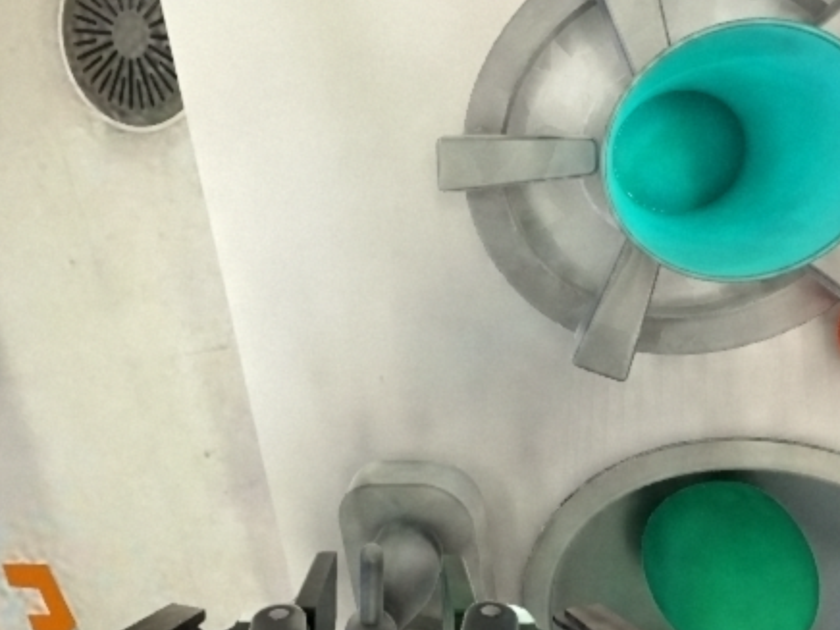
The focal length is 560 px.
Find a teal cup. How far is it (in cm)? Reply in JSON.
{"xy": [744, 133], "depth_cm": 16.0}
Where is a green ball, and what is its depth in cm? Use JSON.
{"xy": [736, 584], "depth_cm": 20.7}
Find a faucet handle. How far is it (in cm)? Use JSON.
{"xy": [407, 586], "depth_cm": 19.2}
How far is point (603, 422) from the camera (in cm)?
20.5
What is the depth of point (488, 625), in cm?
11.7
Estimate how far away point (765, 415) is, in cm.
18.9
